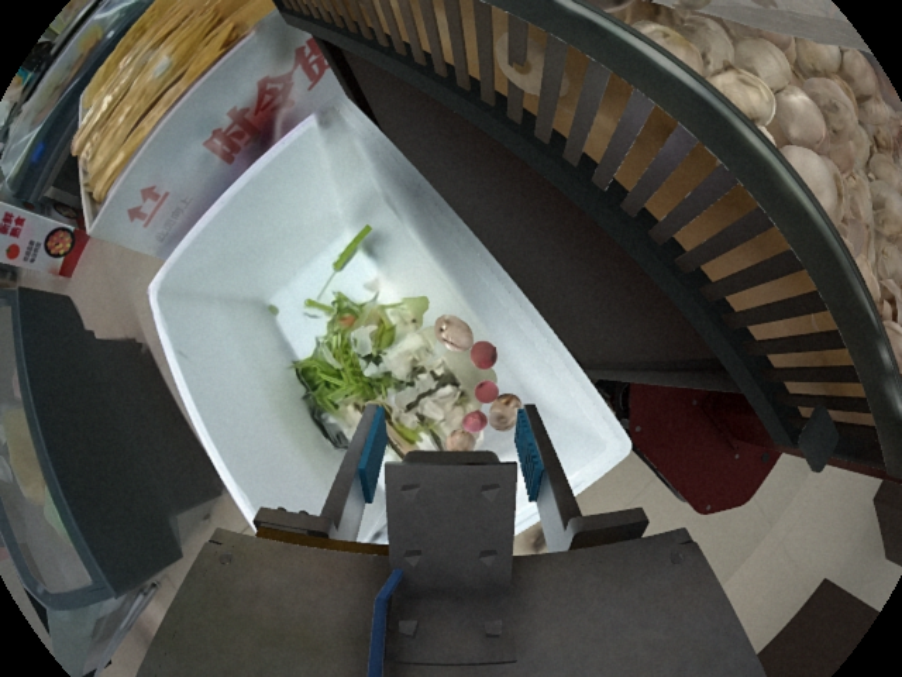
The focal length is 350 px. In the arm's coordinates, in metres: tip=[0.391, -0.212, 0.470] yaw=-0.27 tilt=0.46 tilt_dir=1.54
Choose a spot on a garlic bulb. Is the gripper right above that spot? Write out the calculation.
Garlic bulb: at (502, 406)
Where the gripper would land: (480, 384)
Error right in the picture ≈ 0.036 m
Error up in the picture ≈ -0.037 m
Picture right, in the arm's axes = (cos(yaw), sin(yaw)) = (cos(-0.27), sin(-0.27)) = (0.964, -0.267)
Picture up, in the arm's axes = (-sin(yaw), cos(yaw)) = (0.267, 0.964)
Move = error right × picture right + error up × picture up = 0.036 × (0.964, -0.267) + (-0.037) × (0.267, 0.964) = (0.025, -0.045) m
New position = tip + move = (0.391, -0.212) + (0.025, -0.045) = (0.416, -0.257) m
Length of the move = √(0.025² + (-0.045)²) = 0.051 m
Lined up (within 0.02 m)? 0.051 ≥ 0.02, so no
